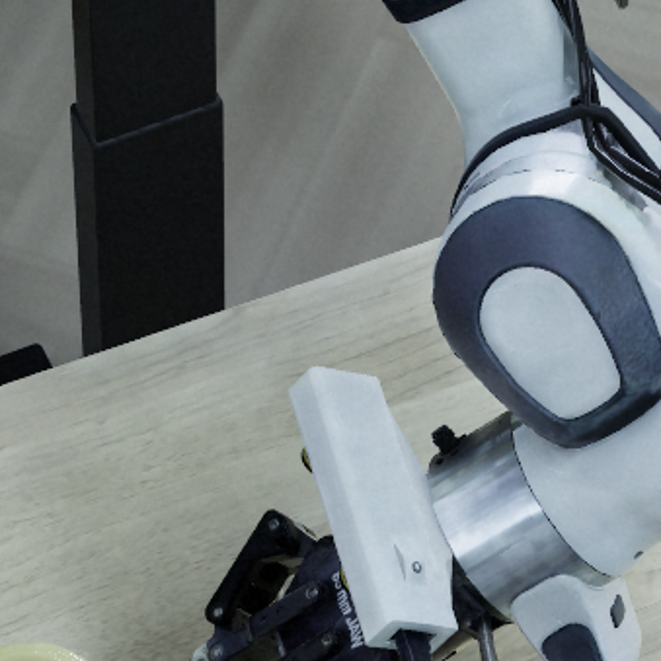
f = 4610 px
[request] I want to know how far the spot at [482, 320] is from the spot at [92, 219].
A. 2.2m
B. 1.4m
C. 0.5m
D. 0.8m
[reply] D. 0.8m
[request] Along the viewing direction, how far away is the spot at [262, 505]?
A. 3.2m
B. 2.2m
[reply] B. 2.2m
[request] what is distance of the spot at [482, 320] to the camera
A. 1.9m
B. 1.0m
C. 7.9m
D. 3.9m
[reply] A. 1.9m
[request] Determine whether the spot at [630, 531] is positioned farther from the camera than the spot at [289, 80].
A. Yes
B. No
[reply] B. No
